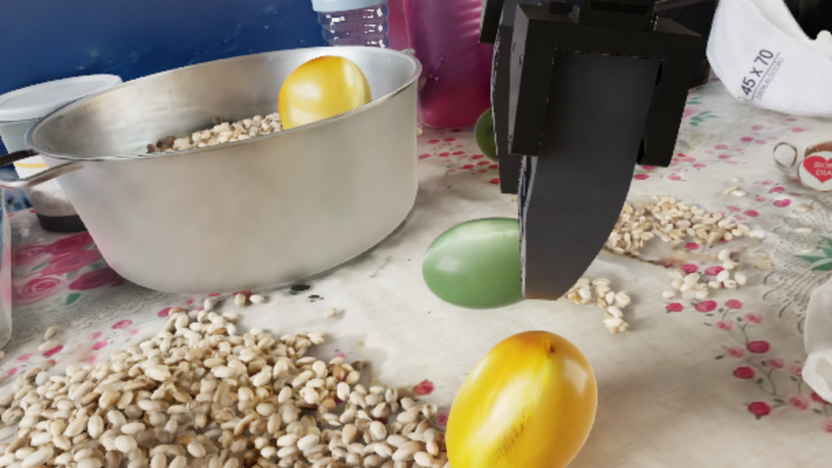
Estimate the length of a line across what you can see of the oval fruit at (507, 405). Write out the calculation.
True size ≈ 5.5 cm
Endpoints: (470, 372), (570, 461)
Size in the image = √((570 − 470)² + (461 − 372)²) = 134 px
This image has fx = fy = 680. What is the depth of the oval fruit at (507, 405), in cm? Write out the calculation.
Depth = focal length × true size ÷ size in the image = 680 × 5.5 ÷ 134 = 27.9 cm
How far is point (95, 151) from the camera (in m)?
0.558
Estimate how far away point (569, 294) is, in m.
0.420
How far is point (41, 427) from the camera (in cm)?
33.3
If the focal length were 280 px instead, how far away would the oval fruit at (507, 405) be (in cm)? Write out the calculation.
Depth = focal length × true size ÷ size in the image = 280 × 5.5 ÷ 134 = 11.5 cm
